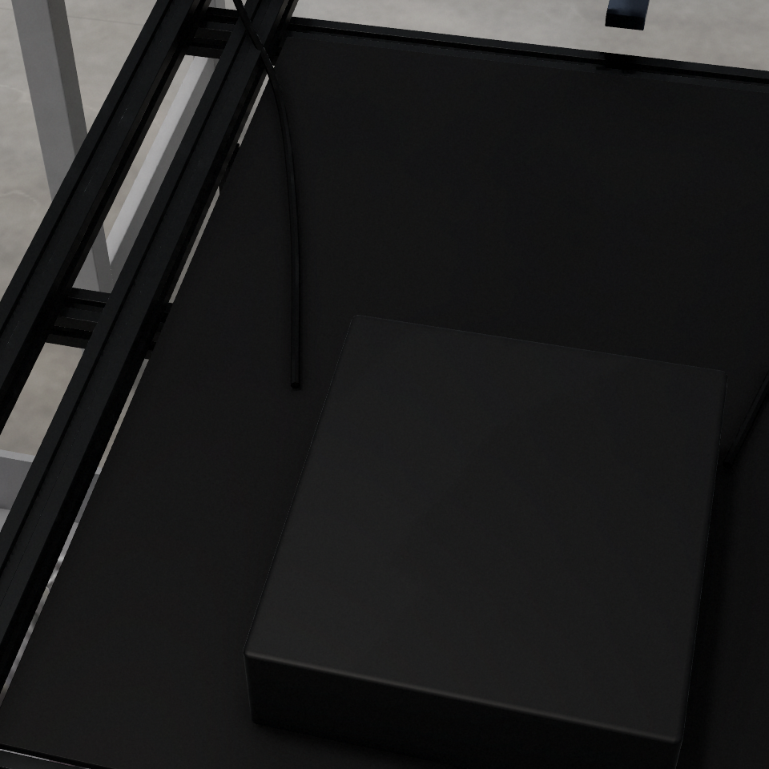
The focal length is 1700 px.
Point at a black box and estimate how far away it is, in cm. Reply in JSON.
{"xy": [575, 482], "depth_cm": 96.3}
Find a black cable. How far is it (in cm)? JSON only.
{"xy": [247, 22], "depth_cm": 132.6}
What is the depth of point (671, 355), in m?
1.117
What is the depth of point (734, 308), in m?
1.142
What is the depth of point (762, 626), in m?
0.973
